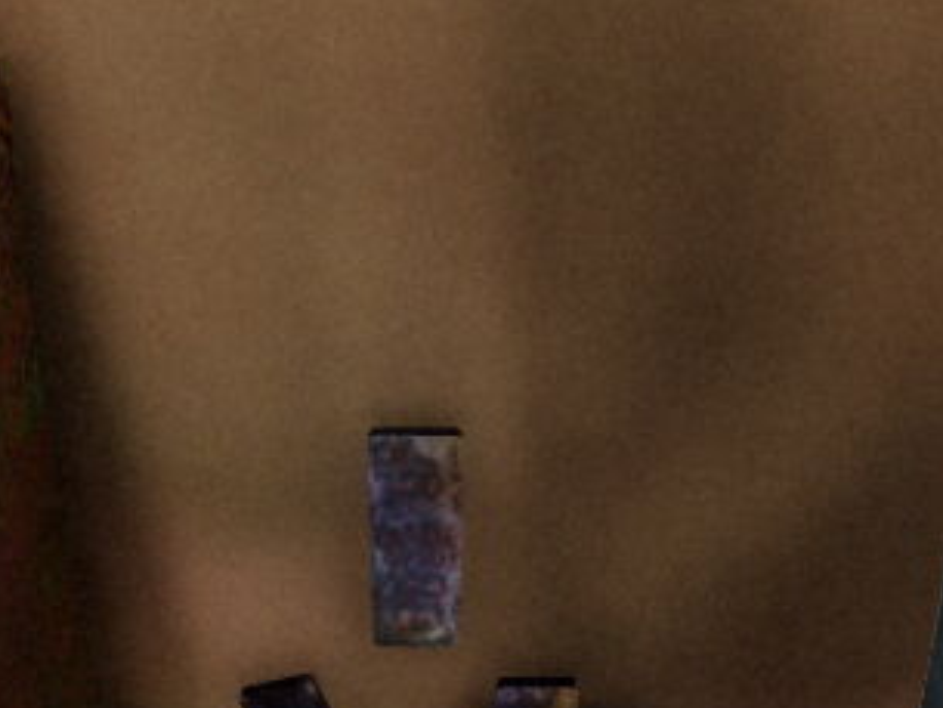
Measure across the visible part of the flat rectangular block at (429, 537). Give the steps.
Actual span: about 1.0 cm
Opposite edges: (371, 537), (462, 537)
Span in pixels = 462 - 371 = 91 px
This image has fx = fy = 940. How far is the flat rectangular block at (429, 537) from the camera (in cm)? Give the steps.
Distance = focal length * actual span / span in pixels = 940 * 1.0 / 91 = 10.3 cm
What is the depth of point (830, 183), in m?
0.087
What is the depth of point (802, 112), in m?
0.084
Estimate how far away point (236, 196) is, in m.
0.090
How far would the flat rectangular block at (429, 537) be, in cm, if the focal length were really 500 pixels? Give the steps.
Distance = focal length * actual span / span in pixels = 500 * 1.0 / 91 = 5.5 cm
